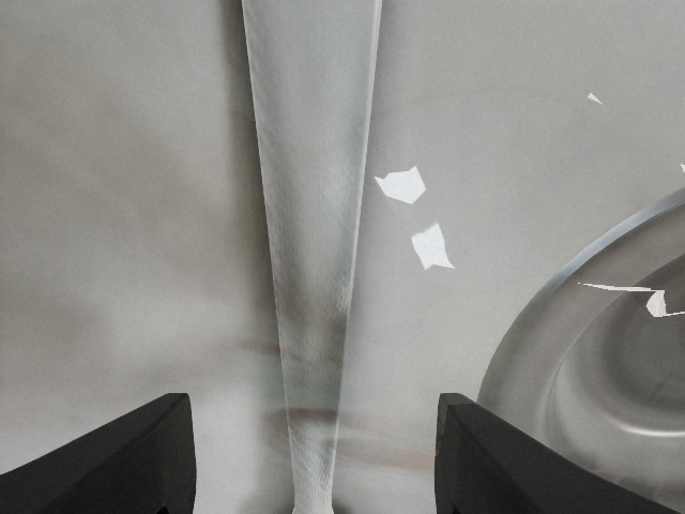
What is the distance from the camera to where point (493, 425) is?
0.076 m

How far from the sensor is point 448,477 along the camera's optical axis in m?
0.085

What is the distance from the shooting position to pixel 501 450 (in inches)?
2.63

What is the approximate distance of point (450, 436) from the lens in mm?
84

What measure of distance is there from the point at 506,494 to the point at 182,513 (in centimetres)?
4.6

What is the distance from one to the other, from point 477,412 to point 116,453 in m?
0.038

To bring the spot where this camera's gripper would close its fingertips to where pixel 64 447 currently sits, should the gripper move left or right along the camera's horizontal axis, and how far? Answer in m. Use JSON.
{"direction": "left", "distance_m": 0.022}

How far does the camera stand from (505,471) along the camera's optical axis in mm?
61

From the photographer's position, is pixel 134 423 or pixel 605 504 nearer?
pixel 605 504

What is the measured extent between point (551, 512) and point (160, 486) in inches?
1.72

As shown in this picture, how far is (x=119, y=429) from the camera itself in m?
0.074

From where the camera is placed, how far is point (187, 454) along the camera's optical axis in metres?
0.093

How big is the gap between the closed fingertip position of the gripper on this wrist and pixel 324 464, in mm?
20

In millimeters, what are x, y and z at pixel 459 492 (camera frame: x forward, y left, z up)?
(77, -12, -24)

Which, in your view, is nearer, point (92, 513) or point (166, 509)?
point (92, 513)

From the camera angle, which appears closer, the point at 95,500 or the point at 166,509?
the point at 95,500

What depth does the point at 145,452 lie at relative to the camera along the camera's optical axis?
73 millimetres

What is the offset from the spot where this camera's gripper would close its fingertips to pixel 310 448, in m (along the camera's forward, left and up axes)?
(0.016, 0.001, -0.005)

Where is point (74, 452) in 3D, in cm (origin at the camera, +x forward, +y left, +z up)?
(6.6, 2.4, -1.7)

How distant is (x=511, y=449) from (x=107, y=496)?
0.035m

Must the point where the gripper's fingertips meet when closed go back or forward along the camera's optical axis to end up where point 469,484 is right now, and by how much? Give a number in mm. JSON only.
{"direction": "back", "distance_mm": 24}

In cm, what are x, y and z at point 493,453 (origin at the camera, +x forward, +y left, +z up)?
(6.6, -1.3, -1.7)

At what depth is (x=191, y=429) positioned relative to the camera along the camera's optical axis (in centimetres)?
9.5

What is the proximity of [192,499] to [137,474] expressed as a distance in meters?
0.026
